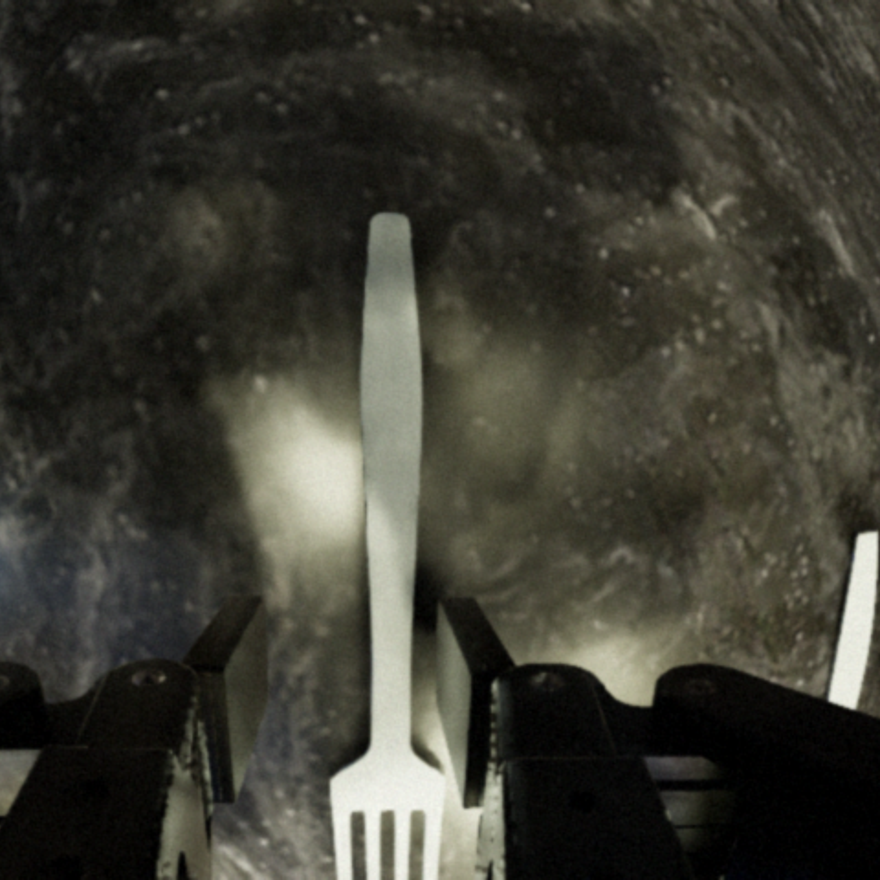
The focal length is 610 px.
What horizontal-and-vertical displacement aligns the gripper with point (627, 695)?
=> right 6 centimetres, then down 2 centimetres
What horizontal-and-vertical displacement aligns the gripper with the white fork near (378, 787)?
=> right 1 centimetre, then down 4 centimetres
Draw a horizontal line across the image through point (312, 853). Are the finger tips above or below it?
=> above
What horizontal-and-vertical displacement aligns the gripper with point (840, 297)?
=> right 12 centimetres, then up 7 centimetres
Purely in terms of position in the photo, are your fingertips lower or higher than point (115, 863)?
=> higher
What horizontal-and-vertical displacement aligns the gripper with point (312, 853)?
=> left 1 centimetre, then down 6 centimetres
